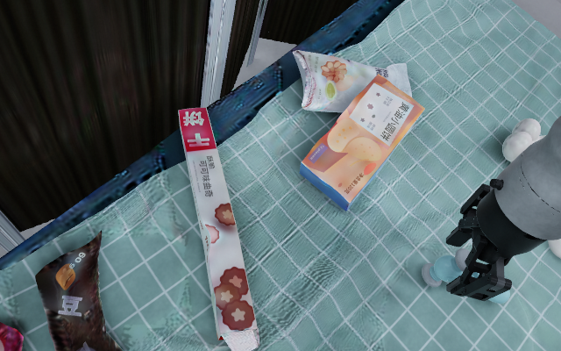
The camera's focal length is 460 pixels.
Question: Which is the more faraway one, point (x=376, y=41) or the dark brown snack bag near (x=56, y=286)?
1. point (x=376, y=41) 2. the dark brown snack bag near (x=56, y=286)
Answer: 1

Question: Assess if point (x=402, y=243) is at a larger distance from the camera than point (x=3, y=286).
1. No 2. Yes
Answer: 2

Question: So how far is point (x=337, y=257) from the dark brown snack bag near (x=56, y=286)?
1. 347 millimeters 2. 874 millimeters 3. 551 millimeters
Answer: 1

